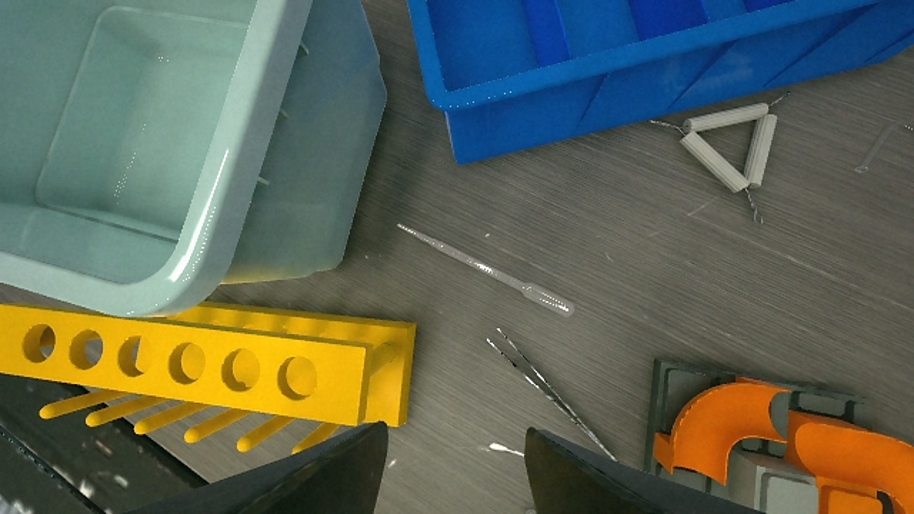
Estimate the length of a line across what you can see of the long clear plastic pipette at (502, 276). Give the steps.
True size ≈ 15.3 cm
Opposite edges: (398, 224), (573, 312)
Size in the image = √((573 − 398)² + (312 − 224)²) = 196 px
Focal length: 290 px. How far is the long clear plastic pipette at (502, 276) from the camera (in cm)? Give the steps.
Distance = focal length × true size ÷ size in the image = 290 × 15.3 ÷ 196 = 22.6 cm
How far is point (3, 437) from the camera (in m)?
0.259
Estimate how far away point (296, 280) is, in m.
0.252
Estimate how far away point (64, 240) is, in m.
0.150
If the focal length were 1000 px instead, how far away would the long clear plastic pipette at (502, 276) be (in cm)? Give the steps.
Distance = focal length × true size ÷ size in the image = 1000 × 15.3 ÷ 196 = 78.1 cm
